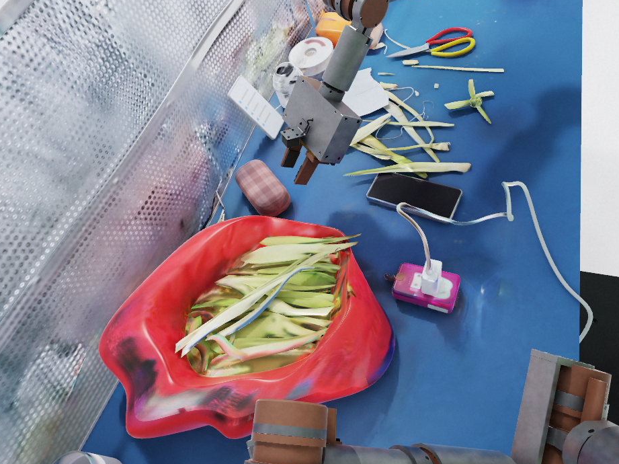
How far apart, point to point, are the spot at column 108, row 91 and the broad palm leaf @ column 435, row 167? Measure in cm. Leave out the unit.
60.1

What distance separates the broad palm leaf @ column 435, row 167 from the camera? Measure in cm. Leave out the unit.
79.4

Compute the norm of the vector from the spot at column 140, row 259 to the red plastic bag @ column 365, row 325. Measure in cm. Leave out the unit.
42.6

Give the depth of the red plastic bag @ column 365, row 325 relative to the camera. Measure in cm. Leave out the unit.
59.2

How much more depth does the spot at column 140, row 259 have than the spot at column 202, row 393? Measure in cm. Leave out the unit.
17.1

